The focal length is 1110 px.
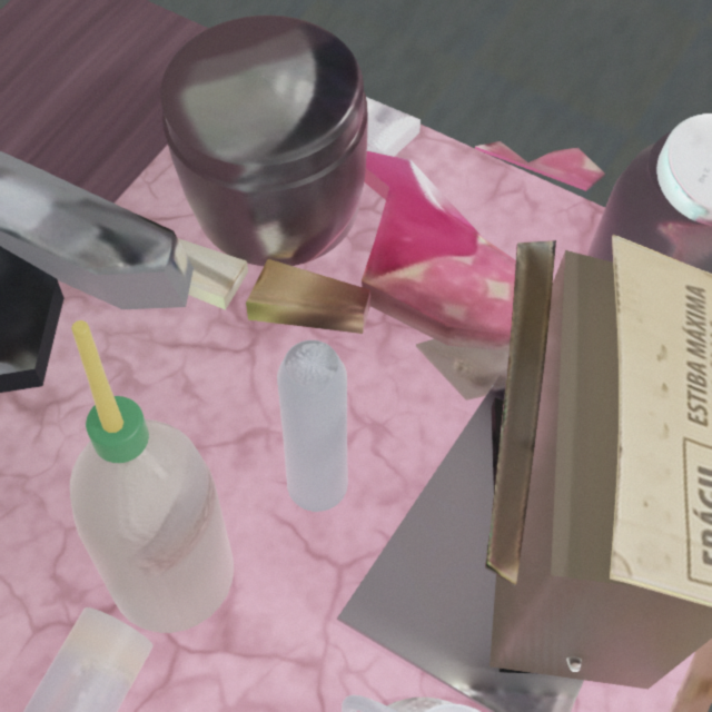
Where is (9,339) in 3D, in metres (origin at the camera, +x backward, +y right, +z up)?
(-1.003, -0.314, 0.015)

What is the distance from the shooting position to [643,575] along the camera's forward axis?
649mm

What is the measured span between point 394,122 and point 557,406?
533 mm

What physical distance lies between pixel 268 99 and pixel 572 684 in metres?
0.54

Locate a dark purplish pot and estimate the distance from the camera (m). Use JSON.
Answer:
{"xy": [229, 96], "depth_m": 0.933}

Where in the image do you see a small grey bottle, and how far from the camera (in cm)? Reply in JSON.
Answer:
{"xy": [322, 387], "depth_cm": 79.6}

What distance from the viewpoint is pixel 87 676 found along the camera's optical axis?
2.737 feet

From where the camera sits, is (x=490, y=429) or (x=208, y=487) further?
(x=490, y=429)

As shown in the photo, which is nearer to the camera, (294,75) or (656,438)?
(656,438)

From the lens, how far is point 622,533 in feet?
2.15

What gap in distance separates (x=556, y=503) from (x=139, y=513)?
0.888 feet

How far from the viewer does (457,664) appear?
34.91 inches

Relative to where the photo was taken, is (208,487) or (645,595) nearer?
(645,595)

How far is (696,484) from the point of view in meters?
0.70

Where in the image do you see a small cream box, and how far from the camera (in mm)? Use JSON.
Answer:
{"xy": [208, 276], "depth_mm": 1070}

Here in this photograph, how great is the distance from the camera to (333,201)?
1.00 meters

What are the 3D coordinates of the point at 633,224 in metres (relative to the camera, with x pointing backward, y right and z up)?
(-0.949, 0.238, 0.113)

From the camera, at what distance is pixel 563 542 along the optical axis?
0.68 meters

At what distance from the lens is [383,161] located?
112.7 cm

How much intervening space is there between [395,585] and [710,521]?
0.31 m
